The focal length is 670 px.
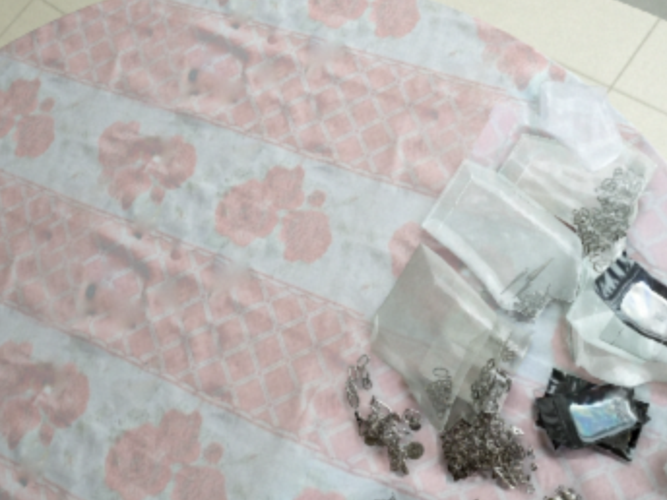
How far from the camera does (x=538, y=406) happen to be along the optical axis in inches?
26.81

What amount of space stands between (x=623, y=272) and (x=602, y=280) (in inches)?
0.96

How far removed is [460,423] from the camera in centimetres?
69.3

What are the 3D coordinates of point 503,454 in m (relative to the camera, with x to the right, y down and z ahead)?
(0.166, 0.199, 0.670)

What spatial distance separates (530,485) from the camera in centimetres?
67.0

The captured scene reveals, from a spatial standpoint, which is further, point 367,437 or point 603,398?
point 367,437

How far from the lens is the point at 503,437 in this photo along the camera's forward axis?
676 millimetres

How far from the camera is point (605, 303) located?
0.684 meters

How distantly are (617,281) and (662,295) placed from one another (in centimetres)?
4.4

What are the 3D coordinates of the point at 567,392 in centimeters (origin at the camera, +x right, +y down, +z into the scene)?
(23.3, 14.2, 67.9)

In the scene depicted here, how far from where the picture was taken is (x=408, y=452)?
0.700 m

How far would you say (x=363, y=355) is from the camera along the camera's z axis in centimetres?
73.5

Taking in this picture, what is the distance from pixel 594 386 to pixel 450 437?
0.497 feet

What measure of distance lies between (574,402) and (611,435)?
0.043 m

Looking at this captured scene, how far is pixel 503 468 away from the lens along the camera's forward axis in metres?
0.676
